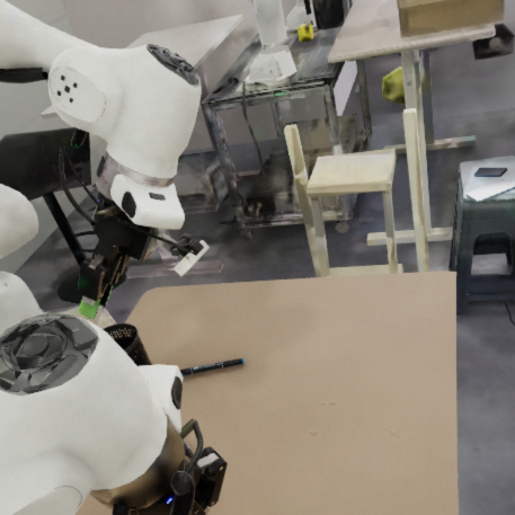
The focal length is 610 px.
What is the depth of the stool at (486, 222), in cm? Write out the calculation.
Physical span ~ 52.3 cm
Edge pixels: (483, 159), (490, 300)
Apparent span = sqrt((490 - 483)**2 + (300 - 159)**2) = 141 px
Depth = focal length * physical span / apparent span = 610 * 52.3 / 141 = 226.3 cm
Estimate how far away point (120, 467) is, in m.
0.447
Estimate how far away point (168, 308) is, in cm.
115.4
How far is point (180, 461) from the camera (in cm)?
51.0
